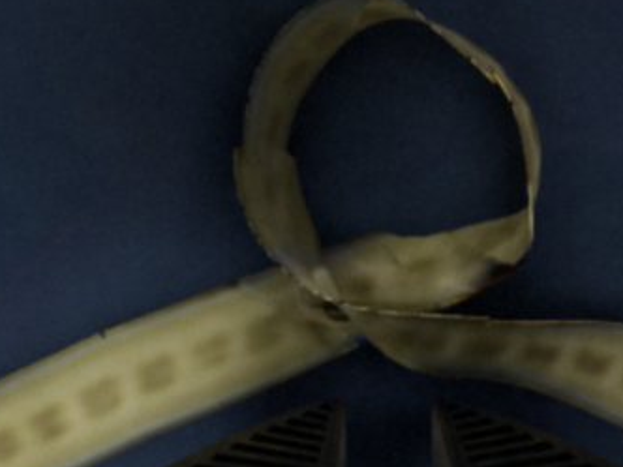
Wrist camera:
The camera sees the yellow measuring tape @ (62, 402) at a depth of 0.180 m.
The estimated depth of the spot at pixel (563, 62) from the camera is 0.172 m.
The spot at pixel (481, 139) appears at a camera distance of 0.175 m.
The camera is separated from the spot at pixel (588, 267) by 0.176 m.
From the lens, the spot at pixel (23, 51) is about 0.177 m away.
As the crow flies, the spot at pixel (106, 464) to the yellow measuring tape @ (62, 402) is 0.014 m.
